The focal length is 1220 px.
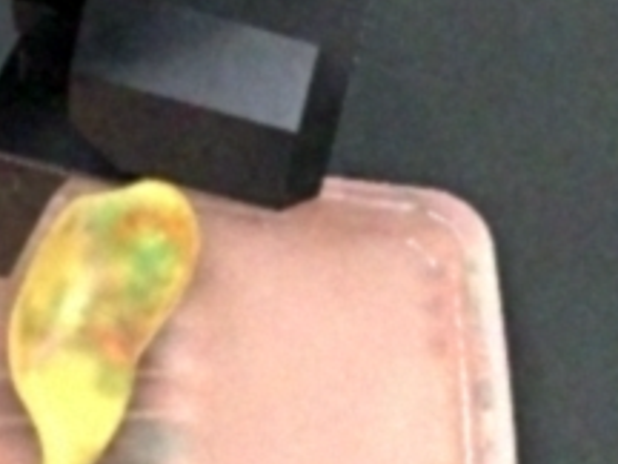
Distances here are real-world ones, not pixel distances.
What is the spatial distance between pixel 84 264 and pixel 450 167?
132 mm

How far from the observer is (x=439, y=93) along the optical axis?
405 millimetres

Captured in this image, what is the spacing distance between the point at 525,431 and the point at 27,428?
131 mm

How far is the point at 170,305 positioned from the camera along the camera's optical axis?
1.033ft

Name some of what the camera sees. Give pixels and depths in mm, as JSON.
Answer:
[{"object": "yellow produce", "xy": [72, 368], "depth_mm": 300}]

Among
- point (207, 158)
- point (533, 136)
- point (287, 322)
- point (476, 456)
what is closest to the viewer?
point (207, 158)

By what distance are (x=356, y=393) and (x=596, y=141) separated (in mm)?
134

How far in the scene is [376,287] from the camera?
35.2 cm

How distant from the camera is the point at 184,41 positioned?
180 millimetres

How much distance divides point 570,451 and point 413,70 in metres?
0.144

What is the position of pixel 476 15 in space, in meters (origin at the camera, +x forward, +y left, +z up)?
(0.431, -0.059, 0.076)

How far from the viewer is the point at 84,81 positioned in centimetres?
18.2

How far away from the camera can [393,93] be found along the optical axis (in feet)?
1.318

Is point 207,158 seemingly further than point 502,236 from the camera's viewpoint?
No

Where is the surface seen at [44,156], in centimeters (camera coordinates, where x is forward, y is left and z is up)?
(20.0, 4.1, 1.2)

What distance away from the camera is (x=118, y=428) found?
0.314m

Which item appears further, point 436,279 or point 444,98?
point 444,98

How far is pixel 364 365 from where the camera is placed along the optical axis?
33.6 cm
